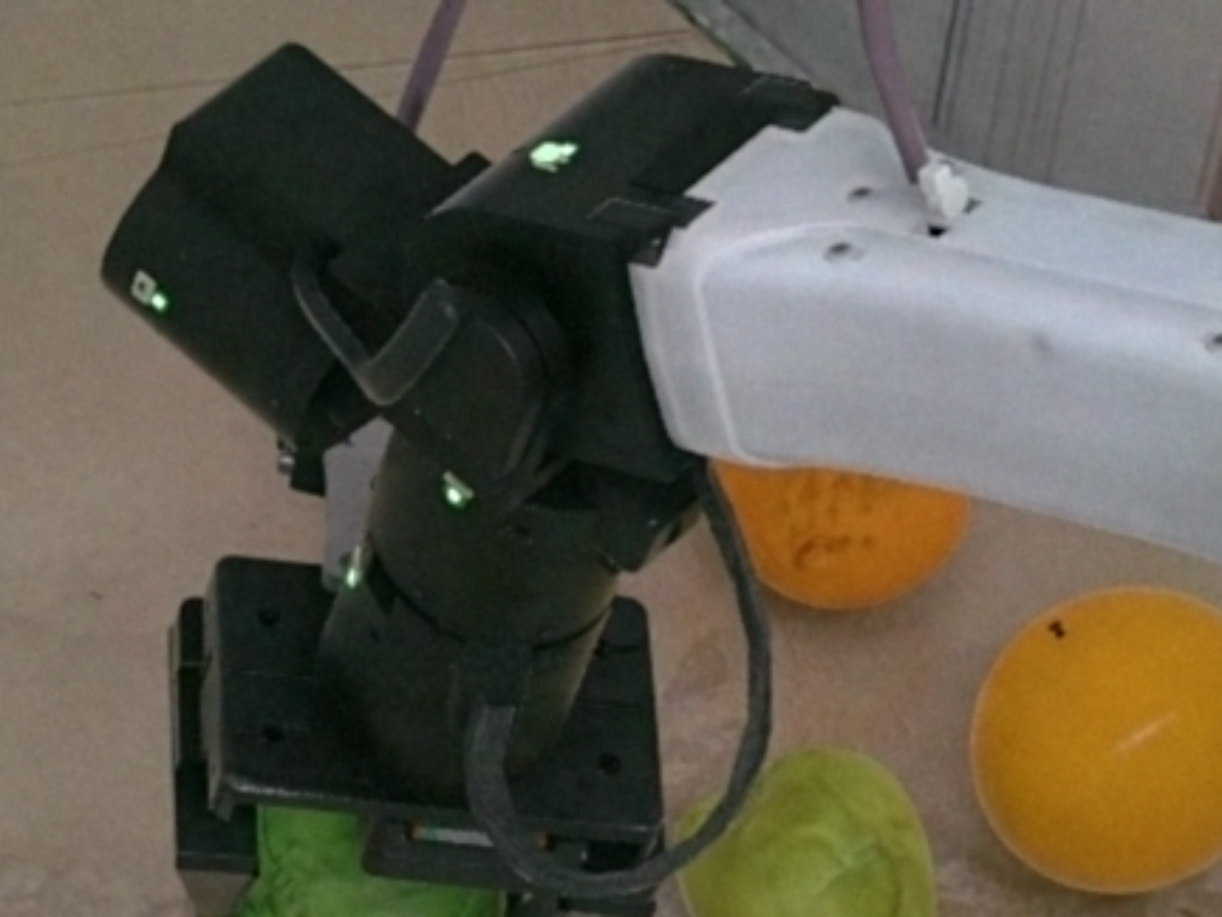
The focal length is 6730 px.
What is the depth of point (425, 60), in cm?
152.5
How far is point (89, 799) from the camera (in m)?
1.699
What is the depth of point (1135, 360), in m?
1.263
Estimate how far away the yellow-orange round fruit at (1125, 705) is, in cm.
167.7
